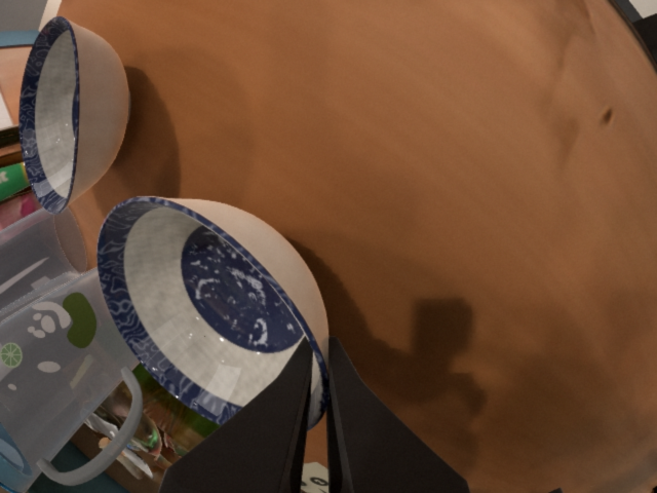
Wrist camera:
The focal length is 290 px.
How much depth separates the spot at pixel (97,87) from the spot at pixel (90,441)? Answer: 153 millimetres
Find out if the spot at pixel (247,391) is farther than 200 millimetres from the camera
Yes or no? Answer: no
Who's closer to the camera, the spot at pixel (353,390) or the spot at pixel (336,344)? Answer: the spot at pixel (353,390)
